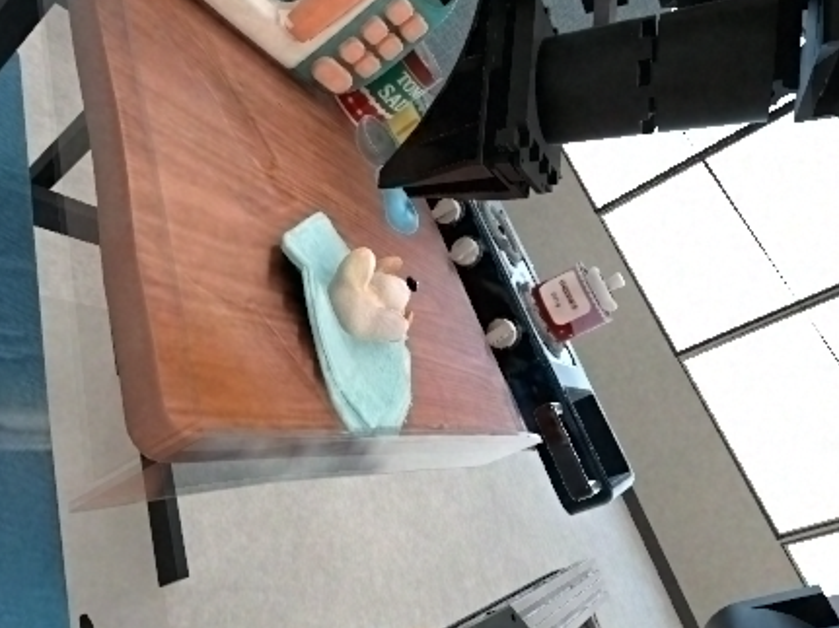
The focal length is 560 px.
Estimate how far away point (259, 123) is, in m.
0.35
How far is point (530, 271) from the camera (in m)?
0.67
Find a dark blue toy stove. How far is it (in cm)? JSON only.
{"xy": [567, 415], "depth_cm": 49.6}
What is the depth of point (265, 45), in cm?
39.5
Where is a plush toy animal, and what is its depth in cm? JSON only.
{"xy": [357, 294], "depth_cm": 28.6}
